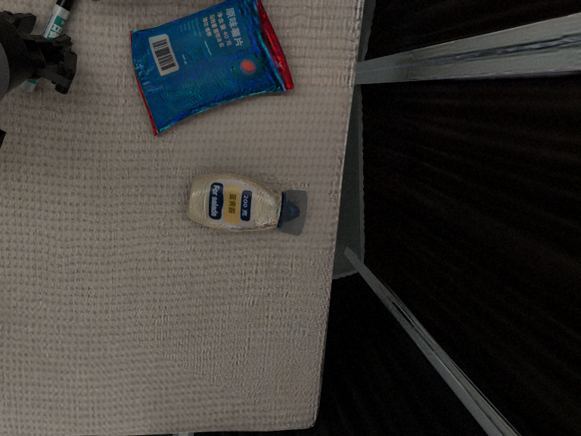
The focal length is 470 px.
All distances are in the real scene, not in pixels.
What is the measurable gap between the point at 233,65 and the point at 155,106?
0.103 meters

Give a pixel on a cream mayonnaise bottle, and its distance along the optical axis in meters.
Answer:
(244, 207), 0.570 meters

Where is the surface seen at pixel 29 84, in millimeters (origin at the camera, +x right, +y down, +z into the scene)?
(-301, -154, 522)

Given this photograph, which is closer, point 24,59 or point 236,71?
point 24,59

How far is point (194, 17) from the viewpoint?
0.518 meters

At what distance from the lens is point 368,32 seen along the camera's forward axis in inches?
44.50

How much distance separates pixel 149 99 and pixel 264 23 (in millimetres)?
160

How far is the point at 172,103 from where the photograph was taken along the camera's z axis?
1.752 ft

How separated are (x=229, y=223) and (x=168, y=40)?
223 mm

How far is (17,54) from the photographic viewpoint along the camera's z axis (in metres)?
0.388

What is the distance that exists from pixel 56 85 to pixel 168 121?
0.433ft

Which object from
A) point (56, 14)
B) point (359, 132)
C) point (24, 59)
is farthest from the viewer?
point (359, 132)

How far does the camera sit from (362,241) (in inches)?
50.21

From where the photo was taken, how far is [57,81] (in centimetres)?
44.3

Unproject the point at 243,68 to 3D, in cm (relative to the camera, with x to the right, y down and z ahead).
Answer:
(-5.5, -17.3, 53.5)

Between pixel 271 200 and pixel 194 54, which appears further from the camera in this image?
pixel 271 200

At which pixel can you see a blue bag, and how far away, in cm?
(198, 69), 52.7 cm

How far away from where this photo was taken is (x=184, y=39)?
516 mm

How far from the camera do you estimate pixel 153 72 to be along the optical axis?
0.524 m
